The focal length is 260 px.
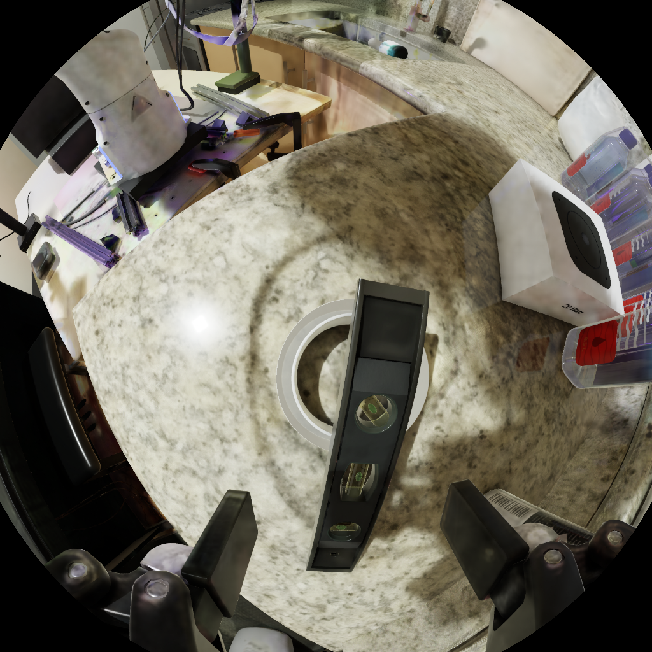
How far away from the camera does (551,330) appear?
0.661ft

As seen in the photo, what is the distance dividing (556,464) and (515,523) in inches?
5.38

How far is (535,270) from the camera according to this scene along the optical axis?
0.516 ft

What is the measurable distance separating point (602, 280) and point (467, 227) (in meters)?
0.16

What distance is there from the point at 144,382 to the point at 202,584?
189 millimetres

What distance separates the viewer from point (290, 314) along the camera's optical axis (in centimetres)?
18.8

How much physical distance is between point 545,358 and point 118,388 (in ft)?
1.35

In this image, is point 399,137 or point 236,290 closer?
point 236,290

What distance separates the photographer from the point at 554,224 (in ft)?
0.48

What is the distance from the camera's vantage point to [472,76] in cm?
32.7

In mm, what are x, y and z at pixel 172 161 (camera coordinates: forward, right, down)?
(306, -252, -271)

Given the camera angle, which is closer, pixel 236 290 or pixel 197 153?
pixel 236 290

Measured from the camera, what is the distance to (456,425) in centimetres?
17.9

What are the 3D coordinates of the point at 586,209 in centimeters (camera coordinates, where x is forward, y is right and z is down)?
(16.3, 30.4, -13.6)

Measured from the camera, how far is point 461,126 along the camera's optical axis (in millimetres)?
258

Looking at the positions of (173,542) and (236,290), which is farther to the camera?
(173,542)

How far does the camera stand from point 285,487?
163 millimetres
